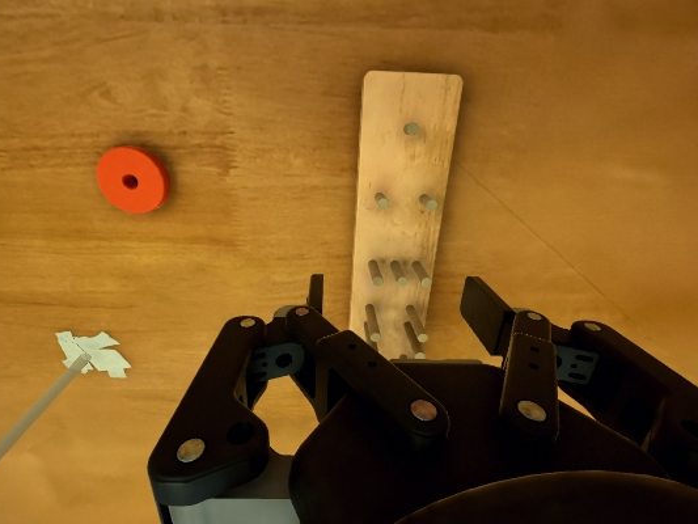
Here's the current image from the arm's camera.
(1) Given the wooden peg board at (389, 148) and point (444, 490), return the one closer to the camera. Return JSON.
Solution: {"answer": "point (444, 490)"}
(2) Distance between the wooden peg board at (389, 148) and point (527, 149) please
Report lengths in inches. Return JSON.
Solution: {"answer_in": 3.4}
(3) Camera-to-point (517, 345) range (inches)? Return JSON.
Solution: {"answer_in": 3.9}
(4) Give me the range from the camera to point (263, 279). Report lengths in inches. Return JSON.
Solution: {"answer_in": 8.6}
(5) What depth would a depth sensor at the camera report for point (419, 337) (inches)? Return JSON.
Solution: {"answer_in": 7.4}
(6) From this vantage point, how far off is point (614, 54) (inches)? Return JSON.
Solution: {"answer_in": 7.1}
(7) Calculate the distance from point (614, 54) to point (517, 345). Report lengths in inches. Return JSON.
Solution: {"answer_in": 7.3}
